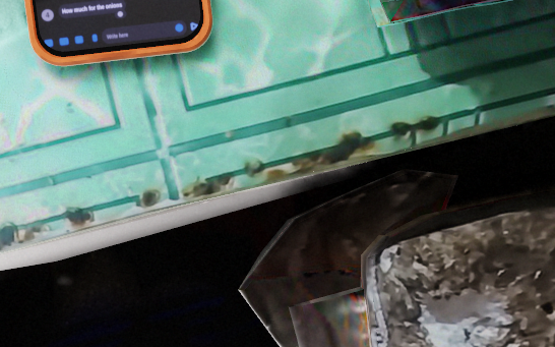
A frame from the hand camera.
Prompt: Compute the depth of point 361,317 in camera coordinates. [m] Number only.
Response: 0.490

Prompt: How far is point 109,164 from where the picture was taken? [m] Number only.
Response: 0.401

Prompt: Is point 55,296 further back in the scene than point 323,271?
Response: Yep

